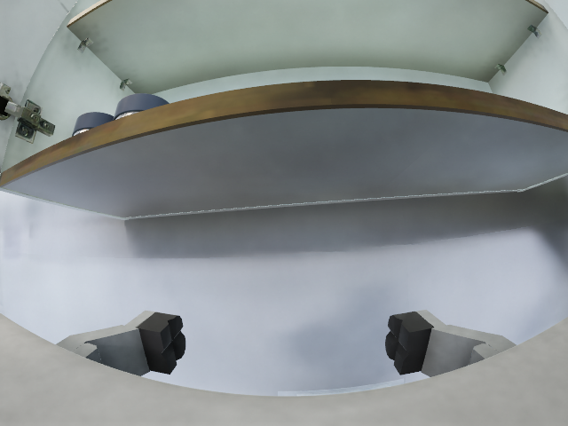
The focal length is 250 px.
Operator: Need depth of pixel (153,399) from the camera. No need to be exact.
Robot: ~3 cm
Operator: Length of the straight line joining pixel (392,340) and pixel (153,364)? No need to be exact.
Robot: ~9 cm
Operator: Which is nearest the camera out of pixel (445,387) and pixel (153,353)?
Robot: Pixel (445,387)
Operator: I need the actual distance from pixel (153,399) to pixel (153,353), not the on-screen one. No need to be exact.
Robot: ~5 cm
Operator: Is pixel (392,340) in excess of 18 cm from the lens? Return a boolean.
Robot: False
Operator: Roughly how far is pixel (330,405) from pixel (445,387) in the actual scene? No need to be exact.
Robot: ~2 cm
